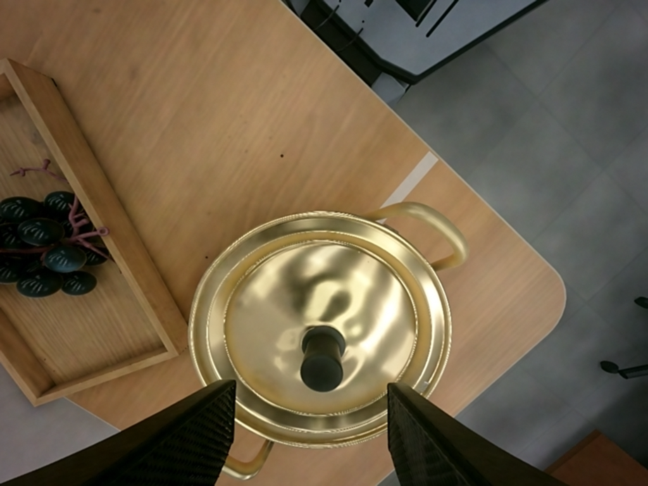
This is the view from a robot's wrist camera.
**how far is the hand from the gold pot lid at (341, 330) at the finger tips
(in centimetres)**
It measures 5.9cm.

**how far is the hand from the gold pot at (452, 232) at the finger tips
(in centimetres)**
It measures 9.9cm.

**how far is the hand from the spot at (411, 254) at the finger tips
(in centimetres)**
It measures 9.5cm.

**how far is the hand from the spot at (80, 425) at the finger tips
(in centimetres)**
It measures 32.7cm.

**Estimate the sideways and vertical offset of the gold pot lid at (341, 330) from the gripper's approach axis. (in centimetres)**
The gripper should go 1.6cm to the right and 1.2cm up.

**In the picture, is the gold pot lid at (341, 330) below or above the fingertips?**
In the picture, the gold pot lid at (341, 330) is above the fingertips.

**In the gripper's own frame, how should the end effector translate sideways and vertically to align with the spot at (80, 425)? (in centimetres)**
To center the spot at (80, 425) on the tool axis, the gripper moves 25.7cm to the left and 11.9cm down.

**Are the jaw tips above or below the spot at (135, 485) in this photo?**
The jaw tips appear above the spot at (135, 485) in the photo.

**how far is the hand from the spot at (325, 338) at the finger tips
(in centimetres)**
It measures 5.0cm.

